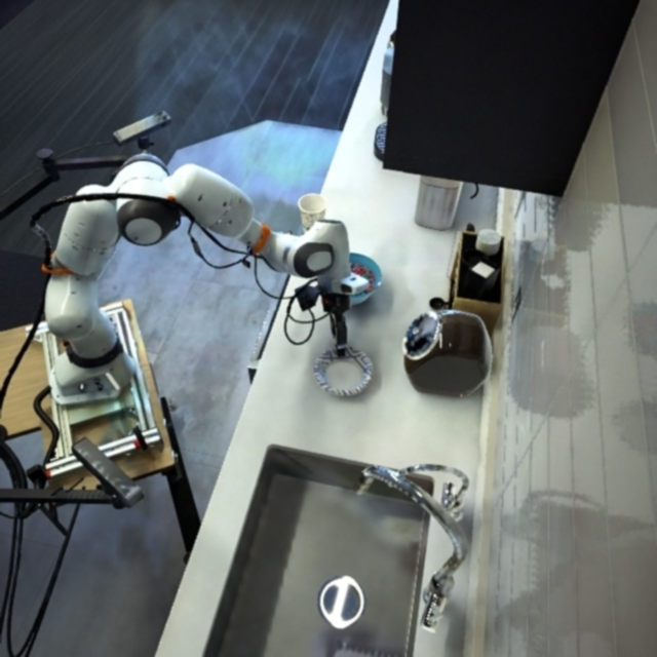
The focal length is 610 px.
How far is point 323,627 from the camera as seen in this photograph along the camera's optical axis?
4.480 ft

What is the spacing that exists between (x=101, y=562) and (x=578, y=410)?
1895mm

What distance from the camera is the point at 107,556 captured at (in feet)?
7.032

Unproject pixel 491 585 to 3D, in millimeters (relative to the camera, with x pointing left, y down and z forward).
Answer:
(-304, 481, 1131)

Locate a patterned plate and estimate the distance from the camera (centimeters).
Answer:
(336, 380), 157.7 centimeters

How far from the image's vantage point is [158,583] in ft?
6.853

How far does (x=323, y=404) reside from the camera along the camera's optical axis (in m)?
1.533

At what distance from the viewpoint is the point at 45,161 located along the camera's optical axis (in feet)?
5.616

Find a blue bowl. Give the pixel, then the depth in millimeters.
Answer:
[354, 300], 1695 millimeters

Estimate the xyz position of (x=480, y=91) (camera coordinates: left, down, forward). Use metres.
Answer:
(-0.252, -0.391, 0.999)

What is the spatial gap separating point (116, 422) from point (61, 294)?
17.66 inches

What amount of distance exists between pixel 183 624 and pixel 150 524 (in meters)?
1.072

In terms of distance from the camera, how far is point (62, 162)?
172.6 cm

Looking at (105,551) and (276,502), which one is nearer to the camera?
(276,502)

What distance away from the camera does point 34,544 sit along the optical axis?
85.37 inches

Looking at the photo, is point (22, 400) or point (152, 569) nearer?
point (22, 400)

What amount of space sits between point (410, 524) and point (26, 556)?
1456mm

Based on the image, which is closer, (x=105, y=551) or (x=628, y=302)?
(x=628, y=302)

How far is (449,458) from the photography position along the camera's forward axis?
4.738 feet
